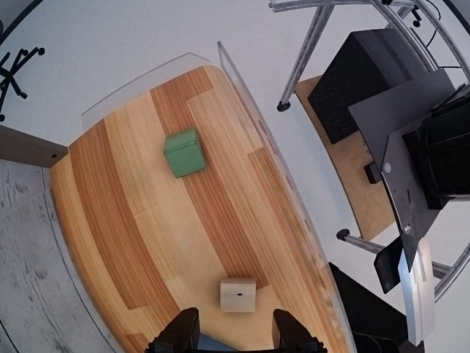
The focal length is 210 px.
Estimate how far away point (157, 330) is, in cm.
16.2
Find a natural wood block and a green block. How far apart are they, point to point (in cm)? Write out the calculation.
Natural wood block: pixel (243, 290), depth ≈ 15.3 cm
Green block: pixel (190, 158), depth ≈ 16.7 cm
Offset across the image ≈ 11.8 cm
Depth offset = 16.7 - 15.3 = 1.4 cm
Distance = √(offset across the image² + depth offset²) = √(11.8² + 1.4²) = 11.9 cm
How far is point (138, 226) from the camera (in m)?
0.174
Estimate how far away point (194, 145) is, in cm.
16.1
